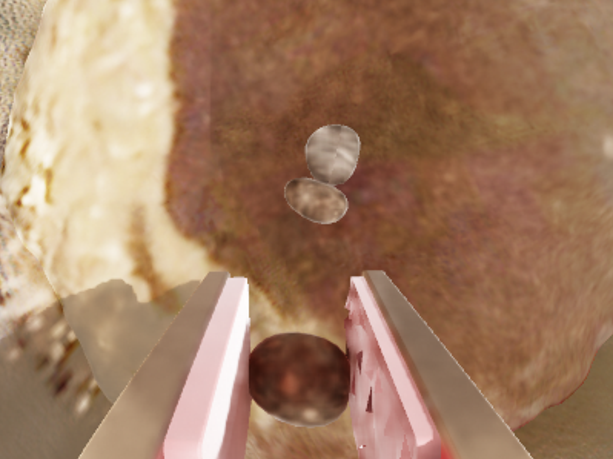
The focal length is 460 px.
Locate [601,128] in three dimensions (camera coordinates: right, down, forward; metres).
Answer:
(0.064, -0.024, 0.084)

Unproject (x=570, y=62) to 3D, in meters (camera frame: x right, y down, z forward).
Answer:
(0.055, -0.037, 0.081)

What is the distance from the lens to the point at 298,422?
68 millimetres

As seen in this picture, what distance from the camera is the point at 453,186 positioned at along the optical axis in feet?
0.350

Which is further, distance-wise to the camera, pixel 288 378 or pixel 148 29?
pixel 148 29

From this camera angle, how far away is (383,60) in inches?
4.14

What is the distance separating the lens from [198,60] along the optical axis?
0.101 metres

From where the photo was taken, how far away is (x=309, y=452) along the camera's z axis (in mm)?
97

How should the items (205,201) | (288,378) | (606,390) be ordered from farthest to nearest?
(205,201)
(606,390)
(288,378)

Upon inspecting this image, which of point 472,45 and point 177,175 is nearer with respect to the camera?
point 472,45

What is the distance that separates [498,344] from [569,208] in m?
0.035

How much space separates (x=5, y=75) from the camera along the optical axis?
82mm

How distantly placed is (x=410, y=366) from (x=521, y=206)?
6.8 cm

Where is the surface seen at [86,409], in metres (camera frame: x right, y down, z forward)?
(-0.052, 0.041, 0.092)

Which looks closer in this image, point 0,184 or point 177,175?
point 0,184

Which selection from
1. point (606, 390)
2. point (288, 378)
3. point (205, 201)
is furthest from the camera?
point (205, 201)

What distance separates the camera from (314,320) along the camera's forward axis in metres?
0.112

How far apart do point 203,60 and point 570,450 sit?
0.125 metres

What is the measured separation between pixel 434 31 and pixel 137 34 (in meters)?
0.066

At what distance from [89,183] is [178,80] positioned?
3.2 cm

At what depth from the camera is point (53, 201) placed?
0.313 feet

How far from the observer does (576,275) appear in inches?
3.59
